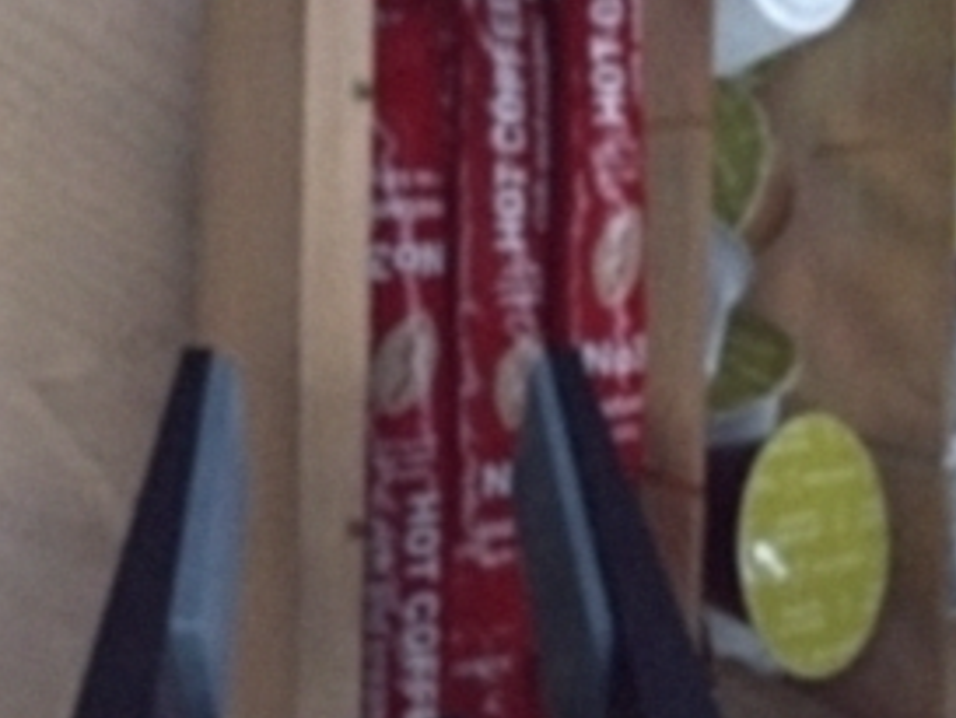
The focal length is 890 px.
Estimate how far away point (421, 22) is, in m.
0.17
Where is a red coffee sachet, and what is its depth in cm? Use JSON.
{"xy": [593, 19], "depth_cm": 16.3}
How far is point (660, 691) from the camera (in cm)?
8.4
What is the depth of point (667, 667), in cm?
8.6
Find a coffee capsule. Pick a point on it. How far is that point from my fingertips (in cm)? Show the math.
Where the fingertips would meet: pixel (379, 426), depth ≈ 12.9 cm
Coffee capsule: pixel (807, 586), depth ≈ 18.4 cm
Forward = object depth − fingertip depth = 18.4 − 12.9 = 5.5 cm
Right of the fingertips ≈ 9.0 cm
Down from the fingertips ≈ 4.4 cm
Total distance = √(forward² + right² + down²) = √(5.5² + 9.0² + 4.4²) = 11.4 cm
